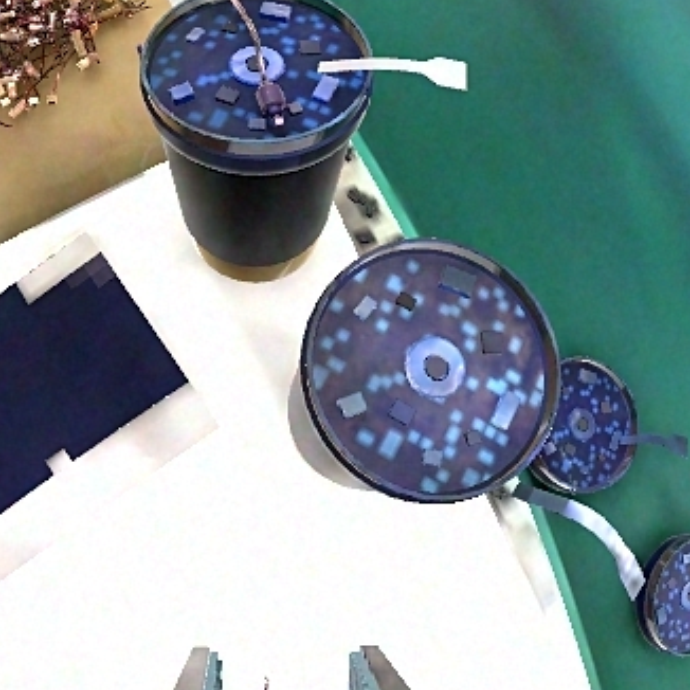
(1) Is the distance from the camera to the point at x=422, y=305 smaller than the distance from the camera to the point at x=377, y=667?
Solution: No.
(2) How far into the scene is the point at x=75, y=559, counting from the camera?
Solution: Around 225 mm.
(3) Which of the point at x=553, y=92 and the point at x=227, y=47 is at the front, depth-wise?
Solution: That would be the point at x=227, y=47.
